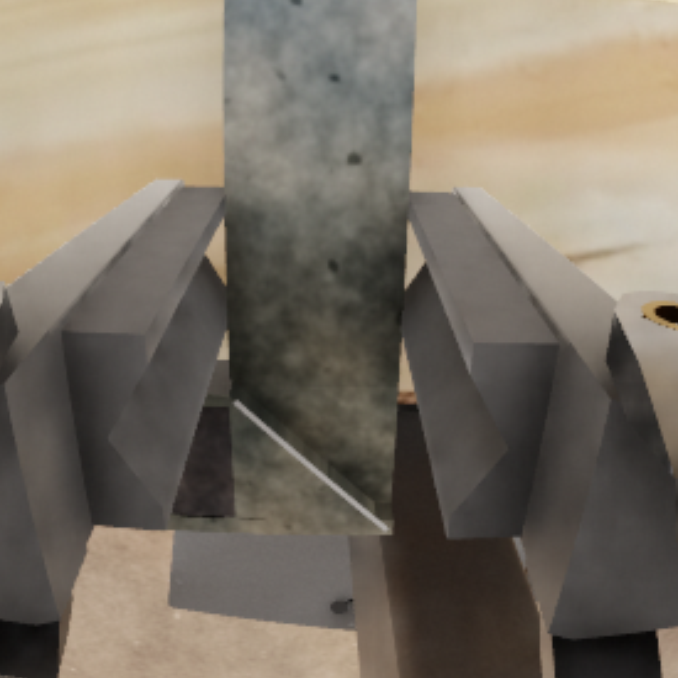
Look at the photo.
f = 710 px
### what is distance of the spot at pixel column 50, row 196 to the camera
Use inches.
6.0 in.

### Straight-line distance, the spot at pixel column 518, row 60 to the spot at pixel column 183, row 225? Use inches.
3.6 in.

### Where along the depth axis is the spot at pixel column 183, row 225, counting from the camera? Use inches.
3.4 in.

